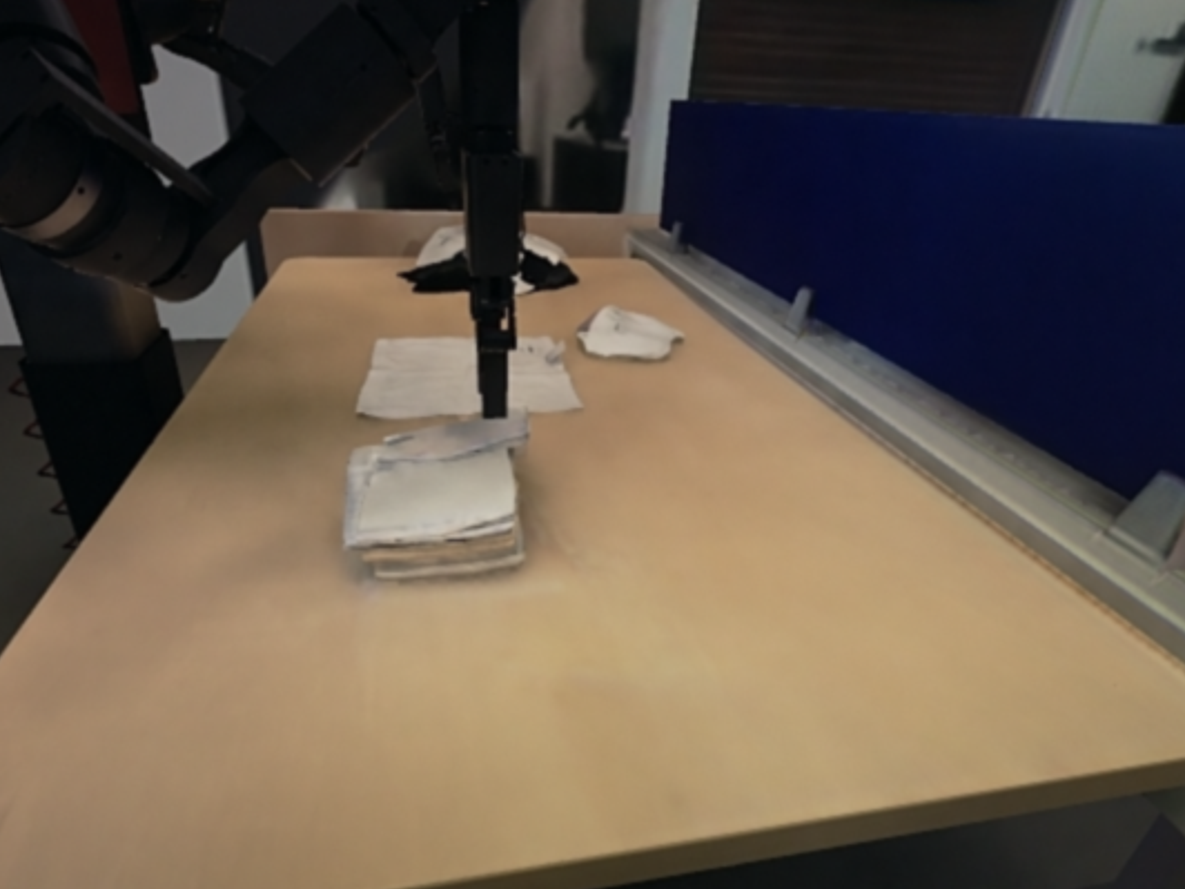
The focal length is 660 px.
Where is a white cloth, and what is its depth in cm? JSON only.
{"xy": [439, 440], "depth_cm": 68.3}
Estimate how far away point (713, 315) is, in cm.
136.1
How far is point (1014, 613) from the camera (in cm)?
58.3
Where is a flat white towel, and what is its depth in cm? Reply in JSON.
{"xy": [388, 395], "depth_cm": 93.6}
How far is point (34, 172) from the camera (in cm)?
32.8
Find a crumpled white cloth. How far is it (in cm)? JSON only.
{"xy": [627, 328], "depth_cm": 115.2}
